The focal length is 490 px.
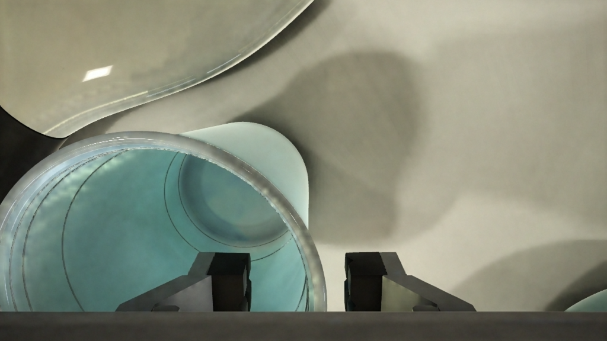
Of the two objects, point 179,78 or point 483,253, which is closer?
point 179,78

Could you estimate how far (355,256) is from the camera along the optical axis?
13.6 cm

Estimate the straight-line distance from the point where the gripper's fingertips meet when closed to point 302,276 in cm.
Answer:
2.3

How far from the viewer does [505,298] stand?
244 mm

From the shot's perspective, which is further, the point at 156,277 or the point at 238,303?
the point at 156,277

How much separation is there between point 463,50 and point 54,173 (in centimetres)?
17.2

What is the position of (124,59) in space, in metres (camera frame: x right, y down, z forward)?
(-0.073, -0.045, 0.197)

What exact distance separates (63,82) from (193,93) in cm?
5.7

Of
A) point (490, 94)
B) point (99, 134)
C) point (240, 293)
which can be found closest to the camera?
point (240, 293)

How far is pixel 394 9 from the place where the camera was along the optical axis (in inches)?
8.48

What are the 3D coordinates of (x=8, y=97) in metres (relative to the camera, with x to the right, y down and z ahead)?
(-0.125, -0.031, 0.206)

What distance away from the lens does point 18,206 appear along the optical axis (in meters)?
0.130

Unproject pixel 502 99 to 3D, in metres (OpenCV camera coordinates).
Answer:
(0.090, -0.032, 0.220)

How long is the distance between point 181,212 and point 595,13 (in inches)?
8.12

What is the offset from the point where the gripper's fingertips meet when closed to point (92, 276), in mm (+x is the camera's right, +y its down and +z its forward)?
(-73, 7, 27)

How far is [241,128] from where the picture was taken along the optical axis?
0.198 m

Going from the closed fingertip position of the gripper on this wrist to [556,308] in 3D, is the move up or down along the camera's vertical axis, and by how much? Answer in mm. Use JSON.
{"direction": "down", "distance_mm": 39}

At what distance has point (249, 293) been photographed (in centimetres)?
14.0

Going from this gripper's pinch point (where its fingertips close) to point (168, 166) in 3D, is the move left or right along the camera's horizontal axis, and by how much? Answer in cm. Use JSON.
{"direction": "left", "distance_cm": 5.9}

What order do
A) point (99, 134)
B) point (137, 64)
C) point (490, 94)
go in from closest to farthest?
1. point (137, 64)
2. point (490, 94)
3. point (99, 134)

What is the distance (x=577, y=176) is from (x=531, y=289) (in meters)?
0.060

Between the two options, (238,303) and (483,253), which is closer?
(238,303)

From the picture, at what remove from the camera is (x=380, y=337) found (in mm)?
82

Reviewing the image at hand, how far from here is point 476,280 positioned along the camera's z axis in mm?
243

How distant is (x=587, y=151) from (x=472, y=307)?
0.502ft

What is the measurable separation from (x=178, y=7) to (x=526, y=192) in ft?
0.576

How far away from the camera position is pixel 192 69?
19.9 centimetres
